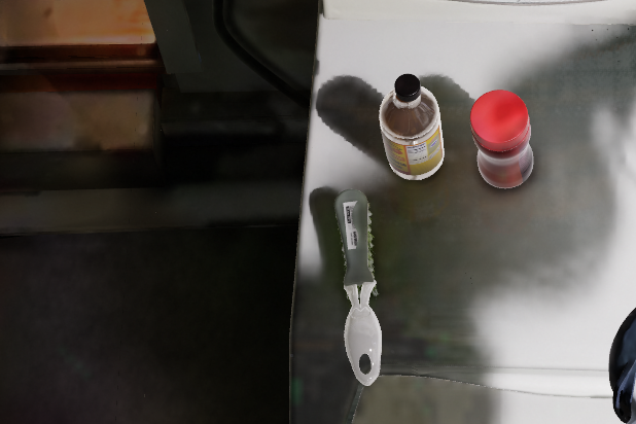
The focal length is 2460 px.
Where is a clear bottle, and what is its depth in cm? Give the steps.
Position in the image: (410, 156)
Opposite edges: (383, 136), (441, 130)
Size in pixels = sqrt((441 - 383)^2 + (136 - 130)^2) = 58 px
Actual size ≈ 6.6 cm
Distance = focal length * actual size / size in pixels = 2460 * 6.6 / 58 = 279.9 cm
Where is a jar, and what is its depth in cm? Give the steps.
Position in the image: (507, 163)
Opposite edges: (477, 164), (533, 155)
Size in pixels = sqrt((533 - 477)^2 + (164 - 155)^2) = 57 px
Actual size ≈ 6.4 cm
Distance = focal length * actual size / size in pixels = 2460 * 6.4 / 57 = 276.2 cm
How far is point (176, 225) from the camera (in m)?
3.785
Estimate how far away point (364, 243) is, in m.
2.733
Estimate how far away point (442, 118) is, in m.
2.847
